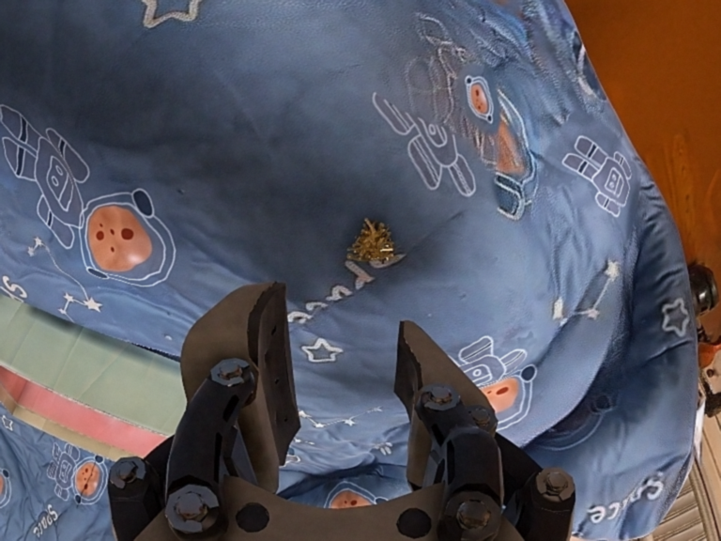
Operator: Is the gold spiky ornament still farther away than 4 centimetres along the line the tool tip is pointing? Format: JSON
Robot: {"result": false}
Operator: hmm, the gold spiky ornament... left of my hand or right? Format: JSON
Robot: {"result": "right"}
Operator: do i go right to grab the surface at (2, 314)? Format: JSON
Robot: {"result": false}
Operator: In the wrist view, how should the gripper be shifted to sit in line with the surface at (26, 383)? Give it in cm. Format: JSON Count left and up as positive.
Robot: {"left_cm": 34.9, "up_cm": -14.9}
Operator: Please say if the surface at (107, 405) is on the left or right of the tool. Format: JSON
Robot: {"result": "left"}
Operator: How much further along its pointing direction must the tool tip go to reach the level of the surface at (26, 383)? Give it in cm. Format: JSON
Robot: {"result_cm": 7.9}
